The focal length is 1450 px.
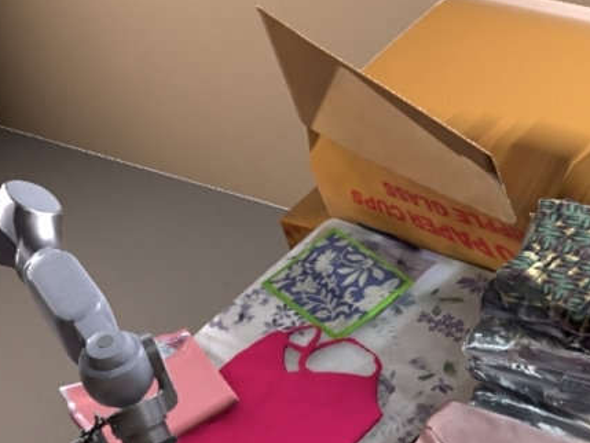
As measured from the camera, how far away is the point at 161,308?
3506mm

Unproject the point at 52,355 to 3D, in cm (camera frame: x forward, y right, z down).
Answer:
(344.8, -57.9, 32.0)

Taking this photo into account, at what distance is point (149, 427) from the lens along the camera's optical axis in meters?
1.793

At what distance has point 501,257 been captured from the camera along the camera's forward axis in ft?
7.124

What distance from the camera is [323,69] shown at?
84.62 inches

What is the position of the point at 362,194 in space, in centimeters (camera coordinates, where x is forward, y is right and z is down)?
(230.9, 10.6, -4.2)

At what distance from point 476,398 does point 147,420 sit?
16.70 inches

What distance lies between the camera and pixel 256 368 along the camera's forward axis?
84.84 inches

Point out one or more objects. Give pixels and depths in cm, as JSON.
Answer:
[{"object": "green bordered blue floral notebook", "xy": [350, 271], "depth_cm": 227.9}]

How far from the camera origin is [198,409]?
2.076 metres

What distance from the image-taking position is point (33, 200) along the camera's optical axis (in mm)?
2043

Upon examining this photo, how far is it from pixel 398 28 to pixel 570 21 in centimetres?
74.0

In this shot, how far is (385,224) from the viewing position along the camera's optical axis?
2321 mm
